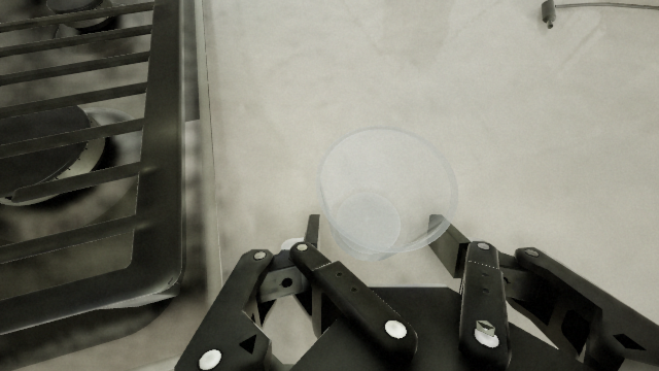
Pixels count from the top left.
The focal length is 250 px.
The depth of the cast iron grate @ [161, 260] is 122 millimeters.
The distance between the lens and the cable connector @ [550, 8] is 281 millimeters.
Looking at the clear plastic cup @ [372, 223] and the spot at pixel [345, 82], what sits nearer the lens is the clear plastic cup @ [372, 223].
As the crow flies, the clear plastic cup @ [372, 223] to the spot at pixel [503, 95] is 184 millimeters.
The difference in camera distance, the spot at pixel [523, 70] minus the spot at pixel [595, 314], is 167 millimeters.
